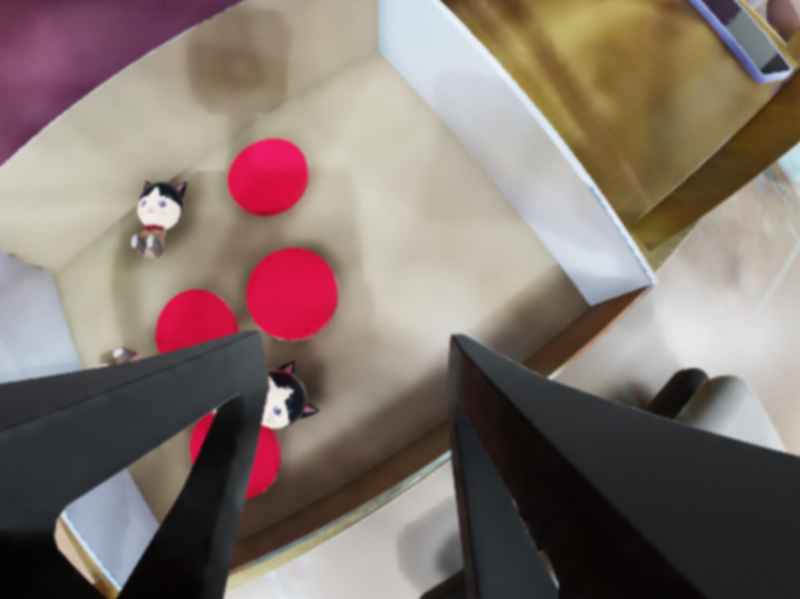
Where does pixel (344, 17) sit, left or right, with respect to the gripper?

Left

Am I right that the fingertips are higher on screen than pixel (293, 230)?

No

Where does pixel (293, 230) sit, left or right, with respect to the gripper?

Left

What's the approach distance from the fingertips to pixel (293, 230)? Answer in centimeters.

13.1 cm

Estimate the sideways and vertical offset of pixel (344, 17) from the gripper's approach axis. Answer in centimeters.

Left: 2.3 cm, up: 10.1 cm

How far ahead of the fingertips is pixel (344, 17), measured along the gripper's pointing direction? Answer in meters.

0.169 m

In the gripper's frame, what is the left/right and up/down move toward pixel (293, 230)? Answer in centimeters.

Left: 4.7 cm, down: 1.2 cm

